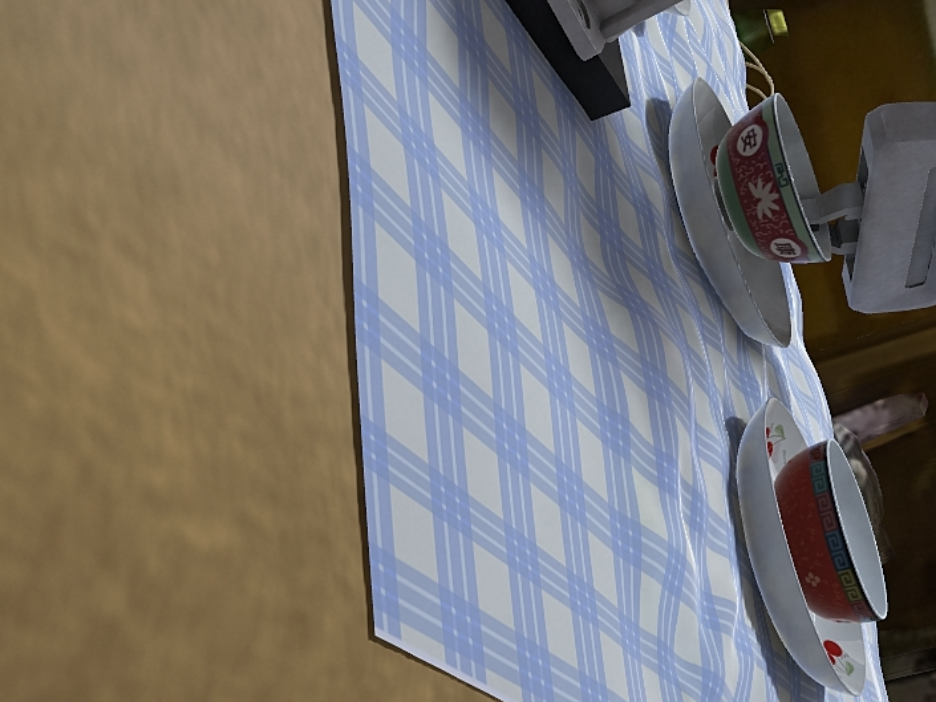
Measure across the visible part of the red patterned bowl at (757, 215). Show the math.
Physical size: about 10.0 cm
Edges: (744, 115), (788, 262)
Size in pixels = sqrt((788 - 744)^2 + (262 - 115)^2) = 153 px
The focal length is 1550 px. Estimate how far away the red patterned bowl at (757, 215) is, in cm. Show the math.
Depth = focal length * physical size / size in pixels = 1550 * 10.0 / 153 = 101.3 cm
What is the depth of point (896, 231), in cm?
107.7
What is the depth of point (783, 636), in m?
0.892
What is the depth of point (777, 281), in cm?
112.7
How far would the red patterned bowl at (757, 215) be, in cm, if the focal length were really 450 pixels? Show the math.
Depth = focal length * physical size / size in pixels = 450 * 10.0 / 153 = 29.4 cm
